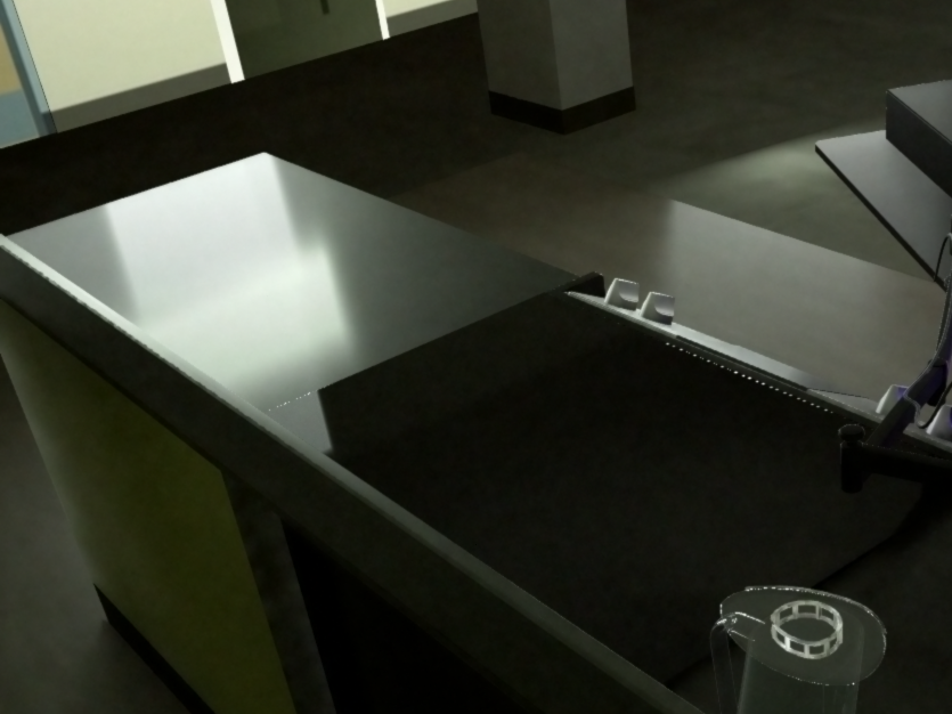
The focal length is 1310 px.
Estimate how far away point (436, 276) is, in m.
2.072
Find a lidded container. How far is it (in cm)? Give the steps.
Position in the image: (790, 638)
Endpoints: (720, 617), (884, 650)
Size in pixels = √((884 − 720)² + (650 − 617)²) = 167 px
True size ≈ 12.5 cm
Depth = focal length × true size ÷ size in pixels = 1310 × 12.5 ÷ 167 = 98.1 cm
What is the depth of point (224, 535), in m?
1.840
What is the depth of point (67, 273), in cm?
226.4
